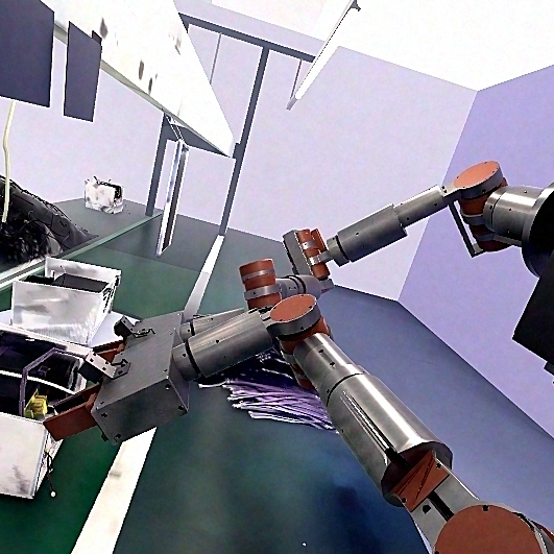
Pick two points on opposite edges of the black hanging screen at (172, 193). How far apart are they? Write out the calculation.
True size ≈ 15.3 cm
Edges: (161, 253), (183, 142)
Size in the image = √((183 − 161)² + (253 − 142)²) = 113 px
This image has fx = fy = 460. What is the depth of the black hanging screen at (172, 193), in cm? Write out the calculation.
Distance from the camera = focal length × true size / size in the image = 460 × 15.3 / 113 = 62.3 cm
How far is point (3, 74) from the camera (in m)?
0.19
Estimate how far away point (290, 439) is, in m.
0.86
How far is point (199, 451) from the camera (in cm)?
75.3
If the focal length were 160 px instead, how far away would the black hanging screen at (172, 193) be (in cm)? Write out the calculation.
Distance from the camera = focal length × true size / size in the image = 160 × 15.3 / 113 = 21.7 cm
